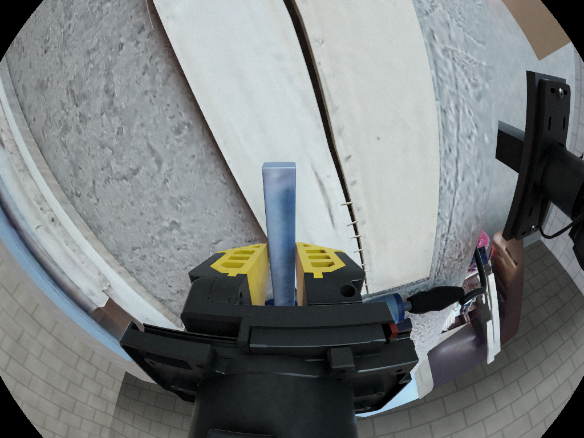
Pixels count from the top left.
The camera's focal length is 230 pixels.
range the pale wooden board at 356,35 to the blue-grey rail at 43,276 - 40.9 centimeters
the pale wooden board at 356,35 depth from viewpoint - 10.6 centimeters
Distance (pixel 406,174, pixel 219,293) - 16.0 centimeters
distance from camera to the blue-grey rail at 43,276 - 16.0 centimeters
